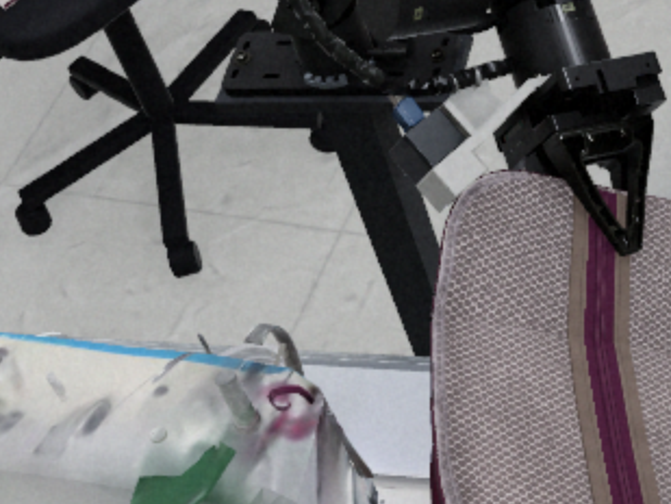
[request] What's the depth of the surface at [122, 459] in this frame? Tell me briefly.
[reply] The camera is 0.880 meters from the surface at [122, 459].
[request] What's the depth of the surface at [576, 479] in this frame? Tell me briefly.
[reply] The camera is 0.820 meters from the surface at [576, 479].
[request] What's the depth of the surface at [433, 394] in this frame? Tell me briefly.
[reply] The camera is 0.840 meters from the surface at [433, 394].
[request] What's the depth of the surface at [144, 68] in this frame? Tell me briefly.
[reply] The camera is 2.396 meters from the surface at [144, 68].
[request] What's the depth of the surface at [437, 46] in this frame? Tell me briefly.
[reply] The camera is 1.339 meters from the surface at [437, 46].
